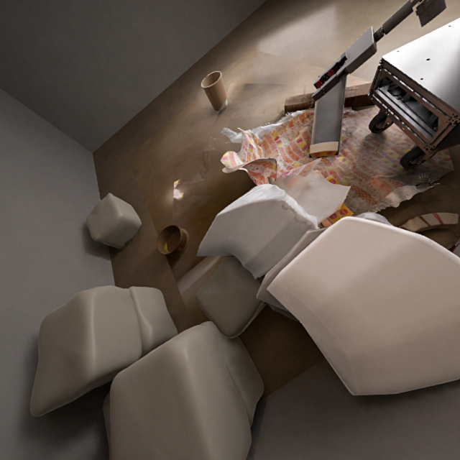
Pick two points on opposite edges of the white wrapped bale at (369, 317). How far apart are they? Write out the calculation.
True size ≈ 37.2 cm
Opposite edges: (327, 360), (442, 246)
Size in pixels = √((442 − 327)² + (360 − 246)²) = 162 px
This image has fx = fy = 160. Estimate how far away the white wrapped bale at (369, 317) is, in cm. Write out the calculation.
Depth = focal length × true size / size in pixels = 160 × 37.2 / 162 = 36.7 cm
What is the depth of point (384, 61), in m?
0.79
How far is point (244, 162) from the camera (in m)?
1.18
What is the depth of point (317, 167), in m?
1.15
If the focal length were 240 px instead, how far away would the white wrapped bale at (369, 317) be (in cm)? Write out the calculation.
Depth = focal length × true size / size in pixels = 240 × 37.2 / 162 = 55.1 cm
